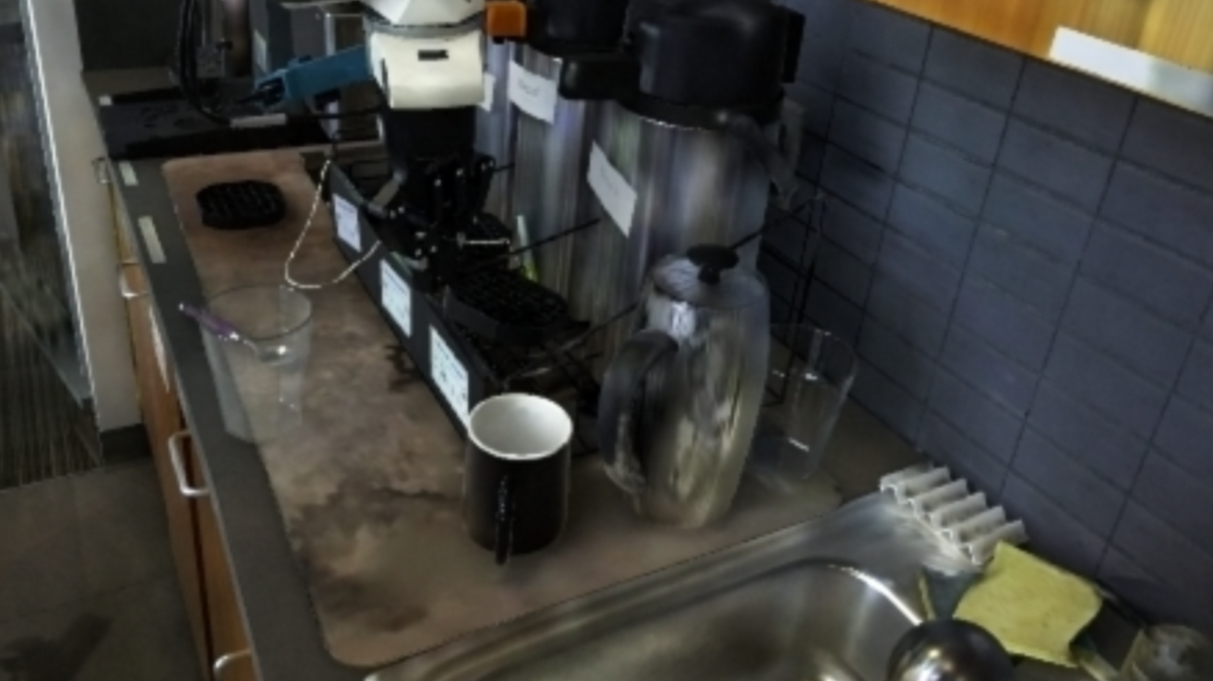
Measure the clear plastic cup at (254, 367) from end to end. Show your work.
Actual size ≈ 13.8 cm
Edge pixels: (254, 285), (254, 442)
Size in pixels = 442 - 285 = 157 px
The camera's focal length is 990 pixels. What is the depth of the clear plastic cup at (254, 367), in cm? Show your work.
Distance = focal length * actual size / size in pixels = 990 * 13.8 / 157 = 87.0 cm
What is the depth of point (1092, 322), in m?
0.770
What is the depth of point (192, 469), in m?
1.251
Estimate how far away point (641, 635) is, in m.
0.736
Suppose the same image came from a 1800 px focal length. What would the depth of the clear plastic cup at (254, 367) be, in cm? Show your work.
Distance = focal length * actual size / size in pixels = 1800 * 13.8 / 157 = 158.2 cm
